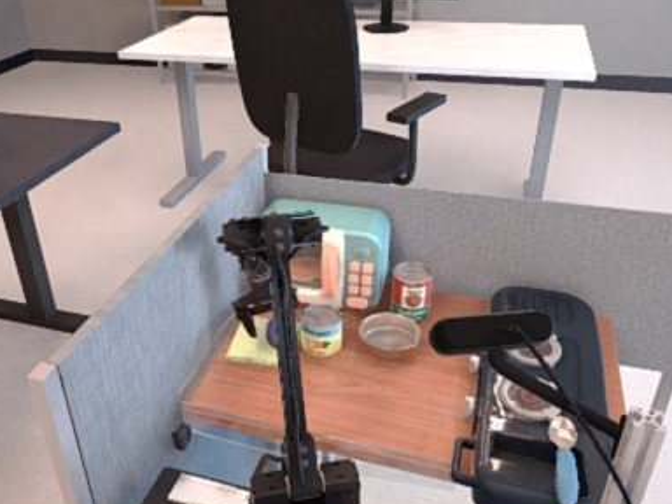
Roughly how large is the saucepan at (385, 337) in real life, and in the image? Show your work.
True span: about 9.4 cm
Endpoints: (360, 337), (419, 337)
Apparent span = 419 - 360 = 59 px
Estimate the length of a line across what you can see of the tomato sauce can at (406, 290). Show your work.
True span: about 6.1 cm
Endpoints: (392, 290), (430, 292)
Apparent span = sqrt((430 - 392)^2 + (292 - 290)^2) = 38 px
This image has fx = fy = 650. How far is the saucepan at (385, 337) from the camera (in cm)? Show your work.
Depth = focal length * true span / apparent span = 650 * 9.4 / 59 = 103.6 cm
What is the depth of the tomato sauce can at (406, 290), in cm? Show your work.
Depth = focal length * true span / apparent span = 650 * 6.1 / 38 = 104.3 cm
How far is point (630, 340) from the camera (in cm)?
110.2
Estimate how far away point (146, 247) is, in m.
2.75
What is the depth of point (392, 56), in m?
2.43
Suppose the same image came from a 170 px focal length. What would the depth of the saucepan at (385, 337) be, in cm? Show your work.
Depth = focal length * true span / apparent span = 170 * 9.4 / 59 = 27.1 cm
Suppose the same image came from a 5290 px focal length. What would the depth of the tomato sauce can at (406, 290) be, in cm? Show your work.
Depth = focal length * true span / apparent span = 5290 * 6.1 / 38 = 849.2 cm
